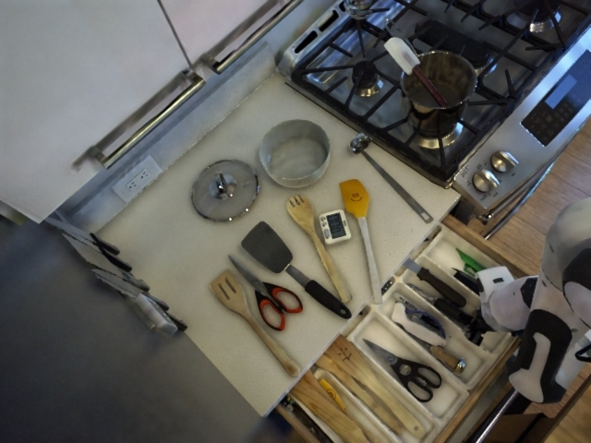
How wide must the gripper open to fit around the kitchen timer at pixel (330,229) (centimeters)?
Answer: ~6.0 centimeters
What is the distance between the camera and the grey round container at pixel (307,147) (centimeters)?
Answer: ~118.6 centimeters
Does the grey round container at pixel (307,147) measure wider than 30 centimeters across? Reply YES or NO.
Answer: NO
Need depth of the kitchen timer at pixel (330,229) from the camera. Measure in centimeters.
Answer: ~107.0 centimeters
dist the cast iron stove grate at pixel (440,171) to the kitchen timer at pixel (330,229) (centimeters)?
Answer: ~29.1 centimeters
